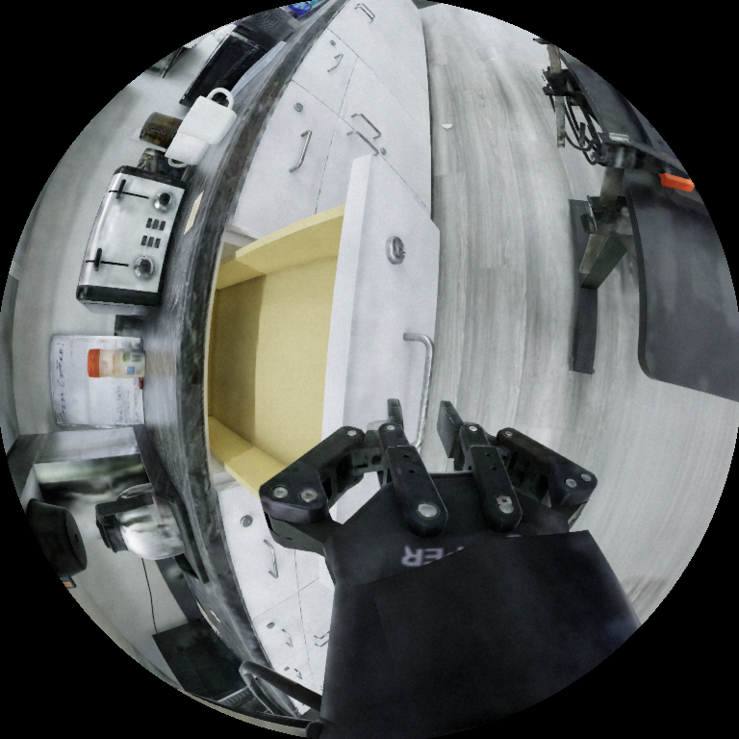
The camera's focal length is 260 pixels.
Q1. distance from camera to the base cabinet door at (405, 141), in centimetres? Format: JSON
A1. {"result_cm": 65.3}

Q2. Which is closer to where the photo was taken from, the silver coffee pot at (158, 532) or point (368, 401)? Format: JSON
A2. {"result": "point (368, 401)"}

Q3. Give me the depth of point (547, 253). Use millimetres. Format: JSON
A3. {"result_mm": 714}

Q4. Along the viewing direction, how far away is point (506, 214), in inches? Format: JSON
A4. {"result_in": 30.9}

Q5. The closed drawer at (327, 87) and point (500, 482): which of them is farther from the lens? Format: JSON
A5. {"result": "closed drawer at (327, 87)"}

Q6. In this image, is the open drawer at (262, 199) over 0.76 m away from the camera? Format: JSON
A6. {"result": false}

